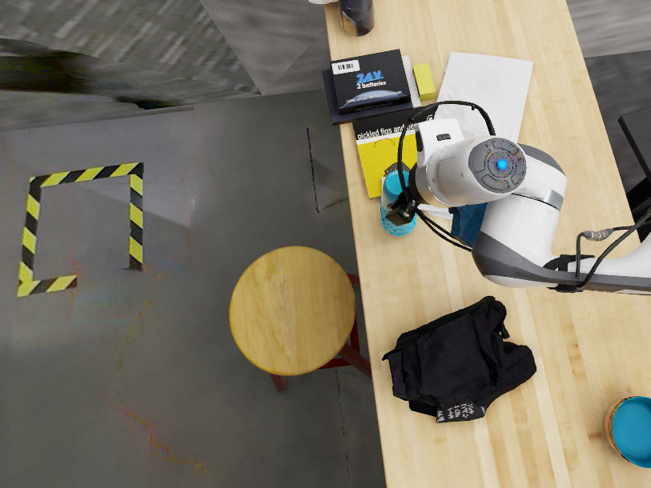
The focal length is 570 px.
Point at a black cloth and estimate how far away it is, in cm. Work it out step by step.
Position in the image: (470, 346)
Edges: (438, 318), (482, 417)
Span in pixels = sqrt((482 - 438)^2 + (417 - 318)^2) = 108 px
Actual span ≈ 19.7 cm
Depth = focal length * actual span / span in pixels = 570 * 19.7 / 108 = 104.0 cm
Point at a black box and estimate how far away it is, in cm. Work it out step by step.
Position in the image: (351, 91)
Edges: (334, 88), (405, 75)
Span in pixels = sqrt((405 - 334)^2 + (88 - 75)^2) = 72 px
Actual span ≈ 16.2 cm
Depth = focal length * actual span / span in pixels = 570 * 16.2 / 72 = 128.2 cm
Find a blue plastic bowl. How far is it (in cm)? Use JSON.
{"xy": [638, 429], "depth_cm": 105.5}
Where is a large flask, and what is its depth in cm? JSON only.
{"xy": [363, 22], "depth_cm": 132.3}
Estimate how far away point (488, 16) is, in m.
1.40
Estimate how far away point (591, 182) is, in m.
1.25
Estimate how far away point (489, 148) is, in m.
0.69
